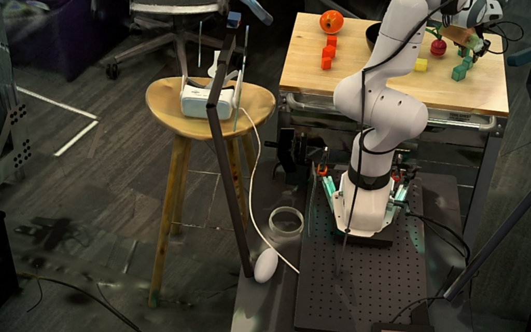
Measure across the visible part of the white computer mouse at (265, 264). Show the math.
Real span ≈ 5.3 cm
Opposite edges: (257, 260), (275, 270)
Span in the image = √((275 − 257)² + (270 − 260)²) = 21 px
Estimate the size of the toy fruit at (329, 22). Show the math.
Real span ≈ 8.2 cm
Opposite edges: (319, 22), (343, 22)
Span in the image = 343 − 319 = 24 px
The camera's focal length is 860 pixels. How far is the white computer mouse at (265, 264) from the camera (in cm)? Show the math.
Distance = focal length × real span / span in the image = 860 × 5.3 / 21 = 217.0 cm
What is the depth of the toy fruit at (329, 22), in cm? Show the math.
Distance = focal length × real span / span in the image = 860 × 8.2 / 24 = 293.8 cm
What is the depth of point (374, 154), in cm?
225.6
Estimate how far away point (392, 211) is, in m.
2.397
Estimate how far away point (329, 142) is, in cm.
277.7
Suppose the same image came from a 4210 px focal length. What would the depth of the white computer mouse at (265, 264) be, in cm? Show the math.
Distance = focal length × real span / span in the image = 4210 × 5.3 / 21 = 1062.5 cm
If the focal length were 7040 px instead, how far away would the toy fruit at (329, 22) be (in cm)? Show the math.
Distance = focal length × real span / span in the image = 7040 × 8.2 / 24 = 2405.3 cm
